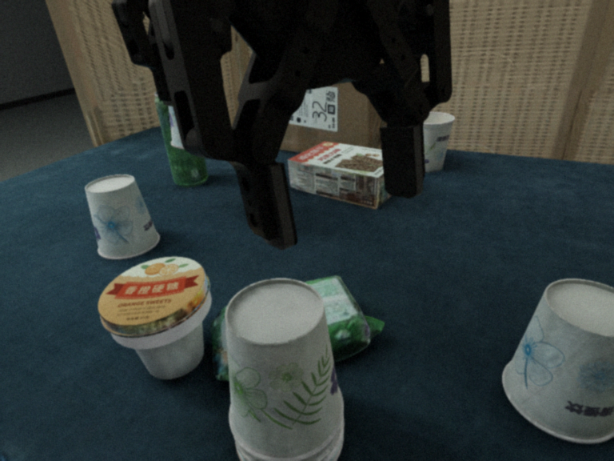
What's the range from the camera to the orange candy tub @ (166, 337)?
Options: 27.3 cm | 38.8 cm

27.3 cm

How far is the orange candy tub @ (166, 337) located from the surface at (297, 430)?
Options: 17.8 cm | 11.3 cm | 7.2 cm

11.3 cm

Now find how far the surface at (352, 210) is from the surface at (201, 123).
Options: 41.9 cm | 78.6 cm

41.9 cm

For this image, determine the depth of the surface at (185, 302).
Options: 5.4 cm | 15.9 cm | 9.2 cm | 27.5 cm

27.5 cm

Of the surface at (352, 210) and the surface at (157, 457), which is a longer way from the camera?
Options: the surface at (157, 457) | the surface at (352, 210)

the surface at (352, 210)

Measure how much further back the surface at (81, 169) is relative to the surface at (592, 185).
Options: 17.9 cm | 10.8 cm | 29.8 cm | 6.5 cm

17.9 cm

Judging from the image, how far is the surface at (592, 185) from the surface at (157, 457)?
Options: 63.3 cm | 115.5 cm

63.3 cm

I want to know how far the surface at (201, 123) is from the camera.
Options: 27.1 cm | 13.8 cm

13.8 cm

